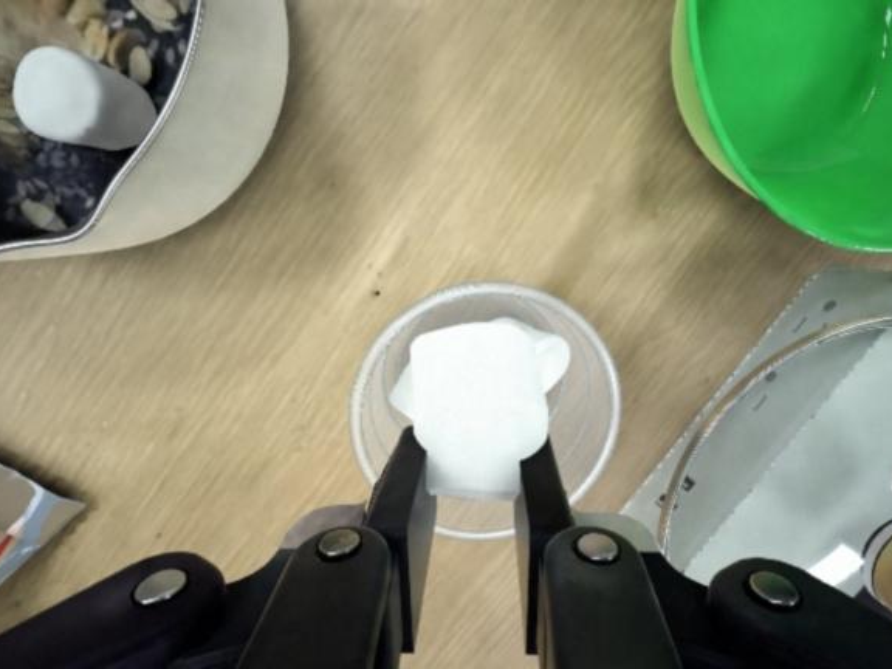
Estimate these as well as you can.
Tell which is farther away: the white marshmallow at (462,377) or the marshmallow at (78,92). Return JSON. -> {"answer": "marshmallow"}
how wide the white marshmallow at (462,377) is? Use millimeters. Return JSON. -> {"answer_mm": 26}
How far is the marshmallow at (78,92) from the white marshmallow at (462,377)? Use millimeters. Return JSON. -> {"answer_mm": 158}
